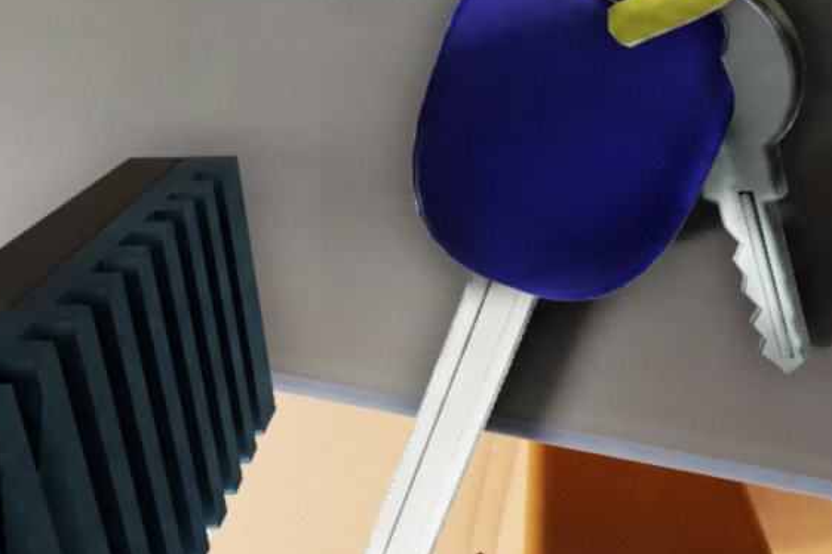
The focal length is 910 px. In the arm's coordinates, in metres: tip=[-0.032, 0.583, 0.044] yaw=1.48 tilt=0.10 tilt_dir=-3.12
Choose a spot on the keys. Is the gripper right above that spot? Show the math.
Keys: at (555, 208)
Where the gripper would land: (559, 256)
Error right in the image ≈ 0.000 m
Error up in the image ≈ 0.005 m
Image right, in the arm's axes = (cos(yaw), sin(yaw)) = (cos(1.48), sin(1.48)) = (0.091, 0.996)
Image up, in the arm's axes = (-sin(yaw), cos(yaw)) = (-0.996, 0.091)
Move = error right × image right + error up × image up = 0.000 × (0.091, 0.996) + 0.005 × (-0.996, 0.091) = (-0.005, 0.000) m
Goal = tip + move = (-0.032, 0.583) + (-0.005, 0.000) = (-0.037, 0.583) m
Length of the move = √((-0.005)² + 0.000²) = 0.005 m
Lined up (within 0.02 m)? 0.005 < 0.02, so yes
